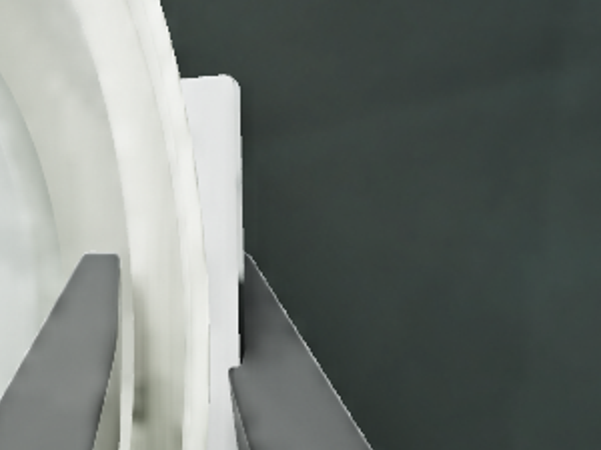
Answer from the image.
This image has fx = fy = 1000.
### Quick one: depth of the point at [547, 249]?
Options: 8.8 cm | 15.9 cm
15.9 cm

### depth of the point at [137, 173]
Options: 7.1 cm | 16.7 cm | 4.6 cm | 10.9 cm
10.9 cm

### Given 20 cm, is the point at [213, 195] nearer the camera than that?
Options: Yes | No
Yes

